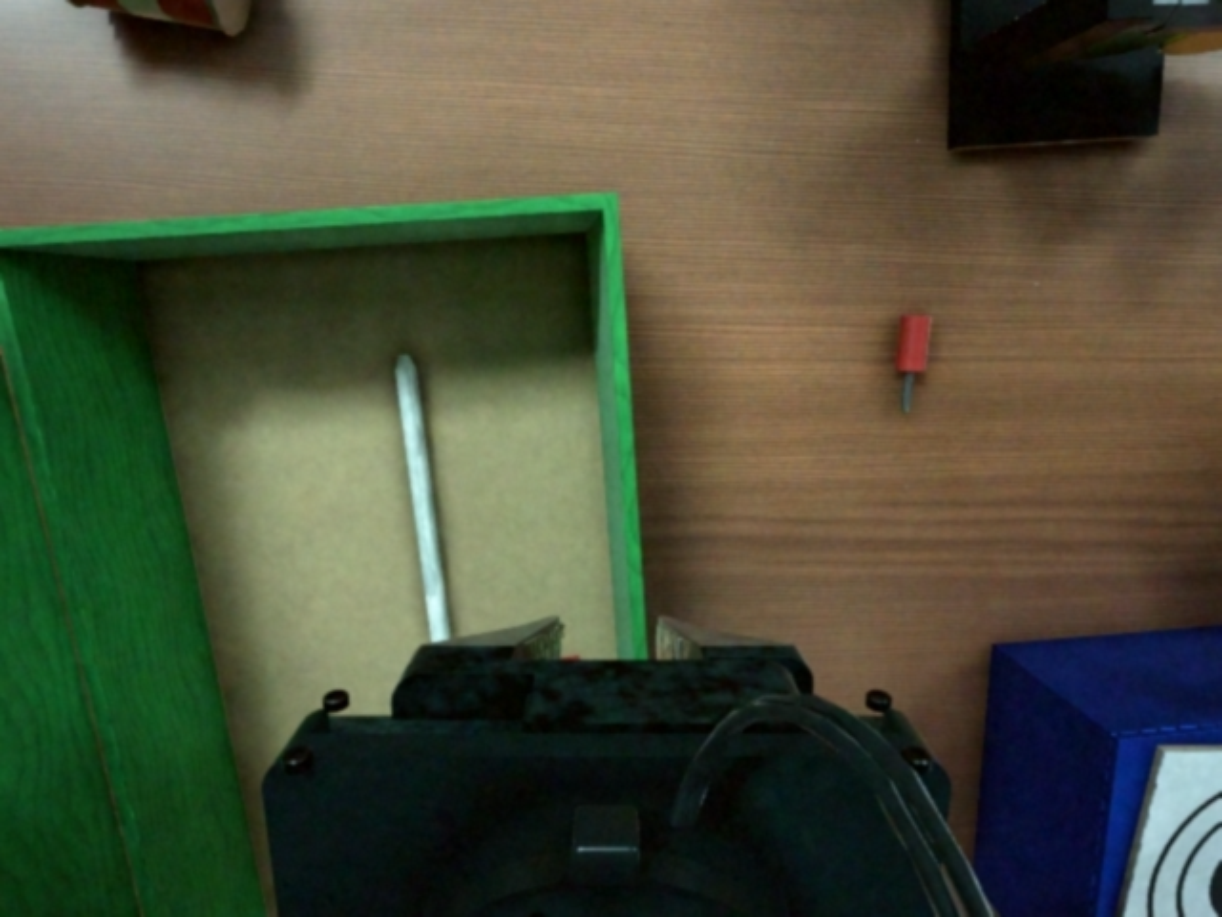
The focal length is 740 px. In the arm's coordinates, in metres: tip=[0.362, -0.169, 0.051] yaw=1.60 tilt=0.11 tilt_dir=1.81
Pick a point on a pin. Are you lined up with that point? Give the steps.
Pin: pixel (909, 348)
Going straight down, the gripper lands at: (581, 513)
Error right in the picture ≈ 0.145 m
Error up in the picture ≈ 0.074 m
Picture right, in the arm's axes = (cos(yaw), sin(yaw)) = (cos(1.60), sin(1.60)) = (-0.029, 1.000)
Picture up, in the arm's axes = (-sin(yaw), cos(yaw)) = (-1.000, -0.029)
Move = error right × picture right + error up × picture up = 0.145 × (-0.029, 1.000) + 0.074 × (-1.000, -0.029) = (-0.078, 0.143) m
Target = tip + move = (0.362, -0.169) + (-0.078, 0.143) = (0.284, -0.026) m
Length of the move = √((-0.078)² + 0.143²) = 0.163 m
Lined up (within 0.02 m)? 0.163 ≥ 0.02, so no
